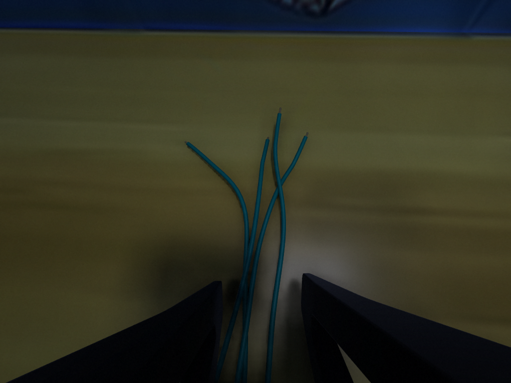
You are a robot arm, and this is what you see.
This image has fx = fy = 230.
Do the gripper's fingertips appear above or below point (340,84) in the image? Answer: Below.
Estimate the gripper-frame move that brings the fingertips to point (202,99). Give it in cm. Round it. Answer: 3 centimetres left, 8 centimetres up, 7 centimetres forward.
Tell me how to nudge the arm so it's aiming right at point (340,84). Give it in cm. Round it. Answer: 5 centimetres right, 9 centimetres up.
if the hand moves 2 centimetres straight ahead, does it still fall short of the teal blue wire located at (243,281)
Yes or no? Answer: No.
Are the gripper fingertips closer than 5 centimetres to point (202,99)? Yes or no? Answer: No.
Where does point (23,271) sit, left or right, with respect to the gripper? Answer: Left.
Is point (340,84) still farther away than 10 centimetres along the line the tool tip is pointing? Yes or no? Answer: No.
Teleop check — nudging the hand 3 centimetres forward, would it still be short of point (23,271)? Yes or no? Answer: No.
